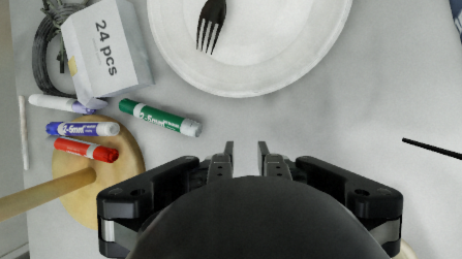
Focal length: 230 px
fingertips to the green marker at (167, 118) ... 0.094 m to the left, 0.014 m up, 0.091 m forward
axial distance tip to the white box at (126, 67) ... 0.096 m
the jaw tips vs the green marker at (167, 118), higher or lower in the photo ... lower
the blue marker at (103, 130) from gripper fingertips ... 0.206 m
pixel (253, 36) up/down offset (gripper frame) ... 0.110 m up
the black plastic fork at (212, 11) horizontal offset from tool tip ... 0.036 m to the left
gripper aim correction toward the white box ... 0.145 m to the left, 0.075 m up
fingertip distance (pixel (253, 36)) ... 0.135 m
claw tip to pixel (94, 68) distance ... 0.236 m
